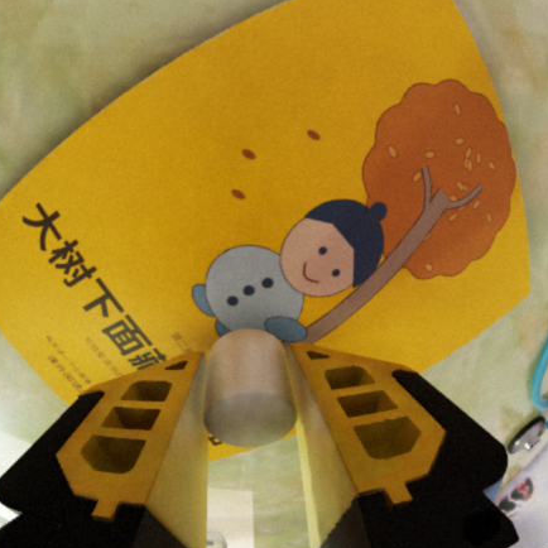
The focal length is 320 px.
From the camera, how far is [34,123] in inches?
3.07

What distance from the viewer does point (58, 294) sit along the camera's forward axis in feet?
0.294

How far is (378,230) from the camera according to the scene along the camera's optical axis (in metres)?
0.093

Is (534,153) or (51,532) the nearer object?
(51,532)

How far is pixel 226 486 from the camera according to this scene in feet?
0.570

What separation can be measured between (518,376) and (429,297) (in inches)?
5.59

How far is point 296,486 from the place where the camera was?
181 mm

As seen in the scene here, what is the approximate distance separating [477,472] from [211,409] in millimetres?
58

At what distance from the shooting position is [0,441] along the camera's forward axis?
150mm

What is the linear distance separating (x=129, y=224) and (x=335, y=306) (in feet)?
0.224

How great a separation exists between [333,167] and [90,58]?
3.33 inches

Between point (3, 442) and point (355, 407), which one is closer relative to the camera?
point (355, 407)

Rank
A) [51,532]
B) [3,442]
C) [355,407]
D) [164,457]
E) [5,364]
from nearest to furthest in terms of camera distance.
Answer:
[51,532] < [164,457] < [355,407] < [5,364] < [3,442]

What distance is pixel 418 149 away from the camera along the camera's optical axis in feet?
0.276

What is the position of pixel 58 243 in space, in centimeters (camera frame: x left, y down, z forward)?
(6.6, -0.8, 8.2)

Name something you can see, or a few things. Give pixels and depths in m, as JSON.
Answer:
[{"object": "small white cylinder", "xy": [239, 373], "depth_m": 0.076}, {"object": "blue stethoscope", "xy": [520, 441], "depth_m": 0.204}]

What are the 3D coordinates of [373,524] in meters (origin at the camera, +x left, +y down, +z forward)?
(-0.014, 0.032, 0.031)

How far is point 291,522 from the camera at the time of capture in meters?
0.212
